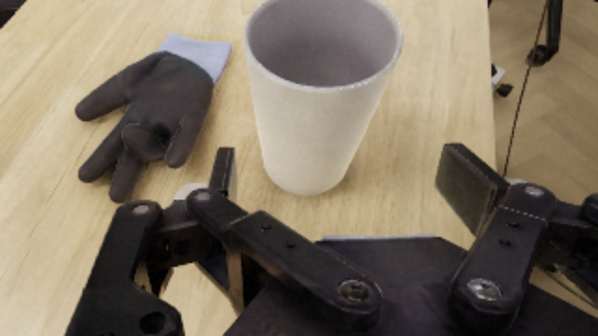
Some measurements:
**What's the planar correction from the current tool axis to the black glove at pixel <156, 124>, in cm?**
left by 12.3 cm, down by 4.4 cm

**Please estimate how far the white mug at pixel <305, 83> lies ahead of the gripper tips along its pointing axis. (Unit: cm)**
12.3 cm

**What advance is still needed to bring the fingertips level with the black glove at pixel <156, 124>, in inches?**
5.7 in

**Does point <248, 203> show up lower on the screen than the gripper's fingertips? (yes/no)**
yes

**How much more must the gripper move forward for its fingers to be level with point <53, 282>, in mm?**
38 mm

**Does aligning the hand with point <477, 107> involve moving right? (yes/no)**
yes

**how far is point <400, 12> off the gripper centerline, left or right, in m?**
right by 0.115 m

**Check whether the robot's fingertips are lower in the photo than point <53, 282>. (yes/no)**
no

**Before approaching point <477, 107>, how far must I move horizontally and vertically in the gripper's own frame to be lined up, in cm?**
right by 15.7 cm, down by 3.2 cm

